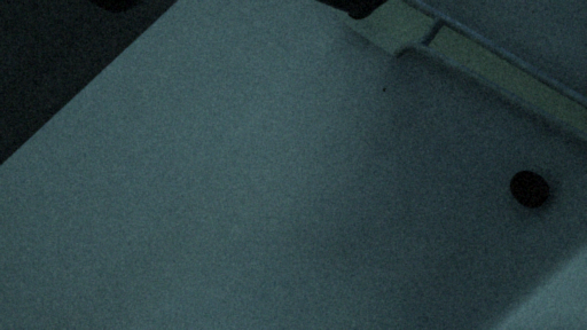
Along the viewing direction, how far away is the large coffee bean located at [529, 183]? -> Roughly 60.9 centimeters.
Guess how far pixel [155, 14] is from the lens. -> 191.2 centimeters, roughly.
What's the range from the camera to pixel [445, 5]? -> Pixel [445, 5] sits about 65.4 centimeters away.
